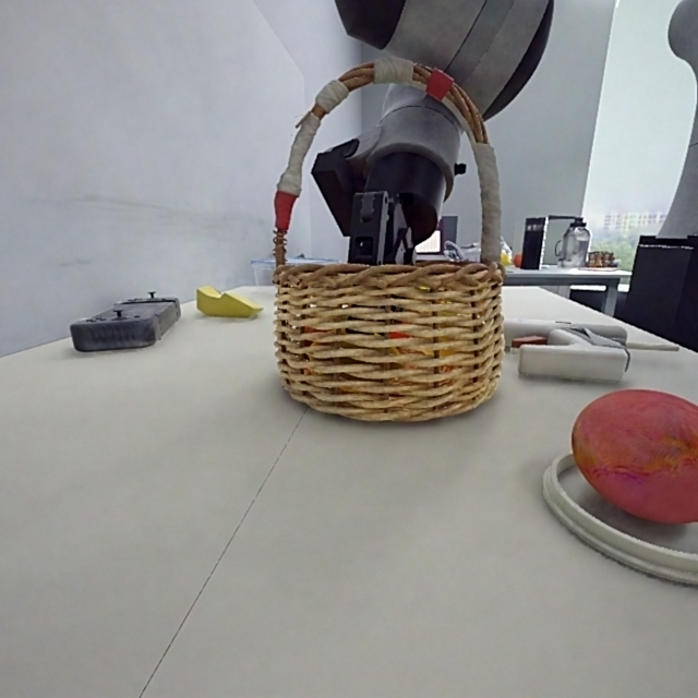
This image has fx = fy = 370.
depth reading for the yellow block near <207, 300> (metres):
0.64
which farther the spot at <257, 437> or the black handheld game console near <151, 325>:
black handheld game console near <151, 325>
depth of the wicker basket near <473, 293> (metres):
0.27
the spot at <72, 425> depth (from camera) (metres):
0.28
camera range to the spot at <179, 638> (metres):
0.13
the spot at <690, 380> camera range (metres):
0.34
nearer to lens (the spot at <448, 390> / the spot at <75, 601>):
spot at <75, 601>
